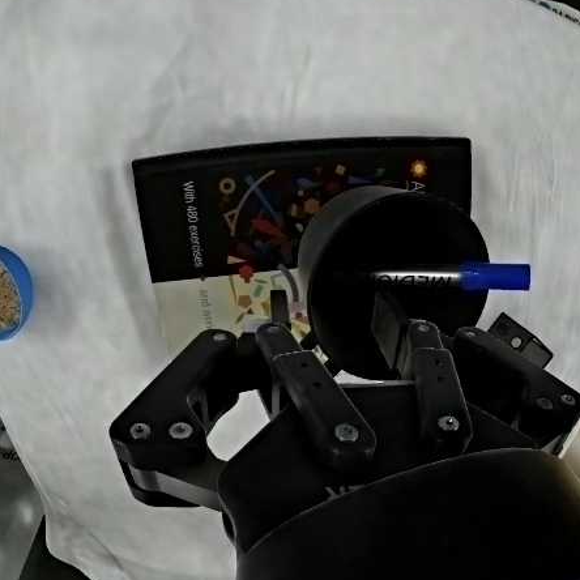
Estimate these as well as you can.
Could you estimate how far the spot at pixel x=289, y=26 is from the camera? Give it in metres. 0.234 metres.
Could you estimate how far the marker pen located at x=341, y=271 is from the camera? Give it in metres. 0.259 metres.
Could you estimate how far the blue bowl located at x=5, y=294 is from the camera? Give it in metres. 0.268 metres.
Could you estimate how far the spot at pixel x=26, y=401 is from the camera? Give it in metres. 0.349 metres.
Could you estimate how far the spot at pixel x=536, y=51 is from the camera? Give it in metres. 0.258 metres.
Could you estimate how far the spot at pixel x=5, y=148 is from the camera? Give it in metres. 0.245 metres.
